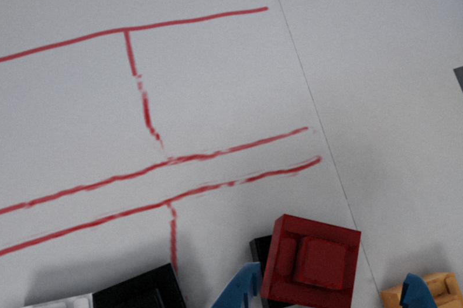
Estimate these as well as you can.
- What gripper opening do I need for the red block seen at (294, 272) in centimetres? Answer in JSON.
- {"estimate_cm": 3.5}
